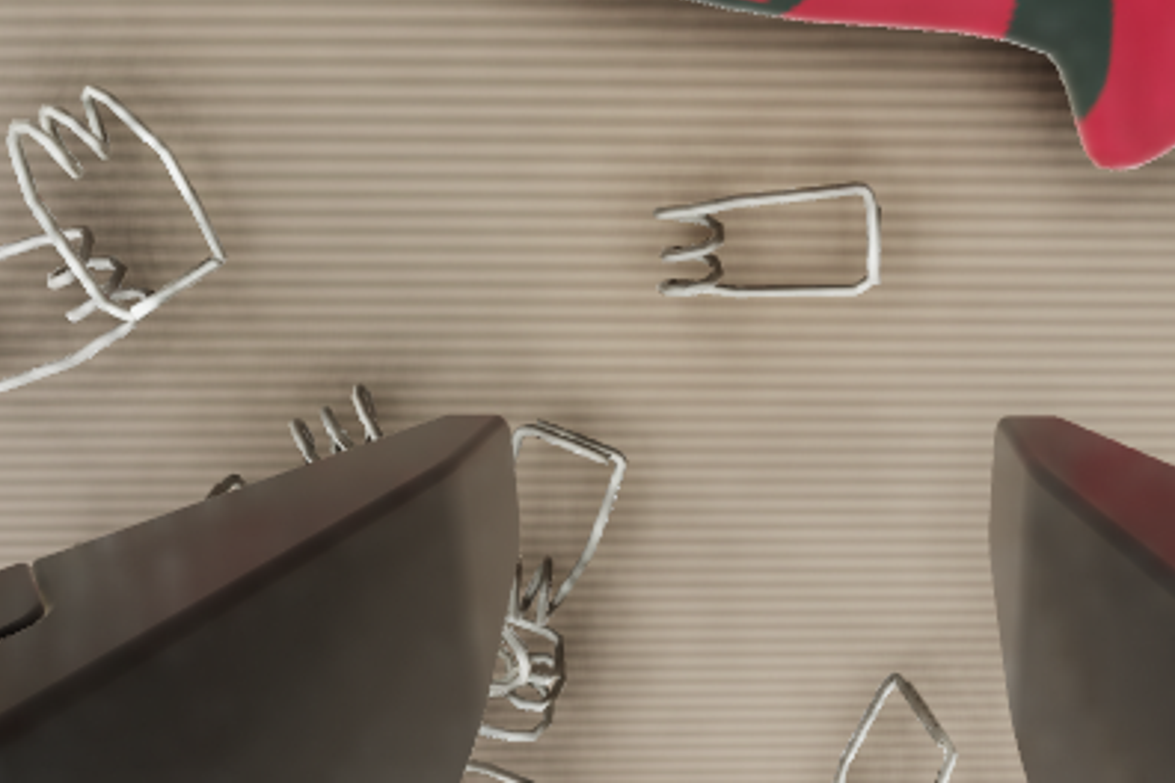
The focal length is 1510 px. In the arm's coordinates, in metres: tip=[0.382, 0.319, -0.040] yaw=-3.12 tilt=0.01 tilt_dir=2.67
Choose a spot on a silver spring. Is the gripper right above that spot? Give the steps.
Silver spring: at (514, 734)
Going straight down, the gripper lands at: (766, 186)
Error right in the image ≈ -0.027 m
Error up in the image ≈ -0.060 m
Image right, in the arm's axes = (cos(yaw), sin(yaw)) = (cos(-3.12), sin(-3.12)) = (-1.000, -0.022)
Image up, in the arm's axes = (-sin(yaw), cos(yaw)) = (0.022, -1.000)
Move = error right × image right + error up × image up = -0.027 × (-1.000, -0.022) + (-0.060) × (0.022, -1.000) = (0.026, 0.061) m
New position = tip + move = (0.382, 0.319) + (0.026, 0.061) = (0.408, 0.380) m
Length of the move = √(0.026² + 0.061²) = 0.066 m
Lined up (within 0.02 m)? 0.066 ≥ 0.02, so no
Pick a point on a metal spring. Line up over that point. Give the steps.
Metal spring: at (704, 253)
Going straight down, the gripper lands at: (766, 186)
Error right in the image ≈ -0.005 m
Error up in the image ≈ -0.004 m
Image right, in the arm's axes = (cos(yaw), sin(yaw)) = (cos(-3.12), sin(-3.12)) = (-1.000, -0.022)
Image up, in the arm's axes = (-sin(yaw), cos(yaw)) = (0.022, -1.000)
Move = error right × image right + error up × image up = -0.005 × (-1.000, -0.022) + (-0.004) × (0.022, -1.000) = (0.005, 0.004) m
New position = tip + move = (0.382, 0.319) + (0.005, 0.004) = (0.387, 0.323) m
Length of the move = √(0.005² + 0.004²) = 0.006 m
Lined up before the move (within 0.02 m)? 0.006 < 0.02, so yes
